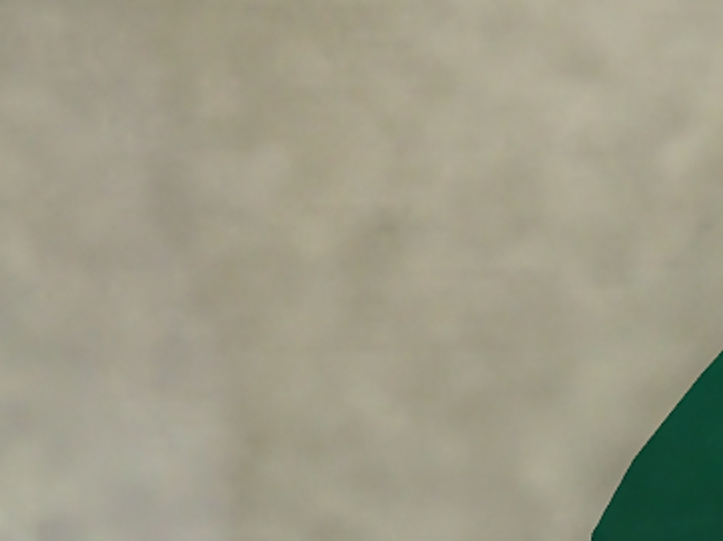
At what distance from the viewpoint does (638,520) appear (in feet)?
0.212

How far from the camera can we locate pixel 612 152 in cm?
7.0

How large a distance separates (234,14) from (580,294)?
0.026 metres

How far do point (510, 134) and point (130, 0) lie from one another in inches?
0.94

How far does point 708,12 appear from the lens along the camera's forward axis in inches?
2.73

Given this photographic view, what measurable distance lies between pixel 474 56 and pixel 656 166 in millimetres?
13

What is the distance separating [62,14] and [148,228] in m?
0.014

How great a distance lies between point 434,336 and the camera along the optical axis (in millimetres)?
71

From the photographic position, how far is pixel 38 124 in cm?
7.3

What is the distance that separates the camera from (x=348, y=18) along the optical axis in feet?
0.233

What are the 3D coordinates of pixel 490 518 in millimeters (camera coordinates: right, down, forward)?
(8, 15, 71)

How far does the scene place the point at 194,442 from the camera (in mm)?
73

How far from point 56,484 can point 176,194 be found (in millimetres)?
19

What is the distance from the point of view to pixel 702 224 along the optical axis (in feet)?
0.229

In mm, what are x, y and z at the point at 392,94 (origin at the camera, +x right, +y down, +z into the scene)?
(2, -10, 71)

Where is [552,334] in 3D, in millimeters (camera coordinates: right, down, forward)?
(11, 4, 71)

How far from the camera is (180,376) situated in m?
0.072
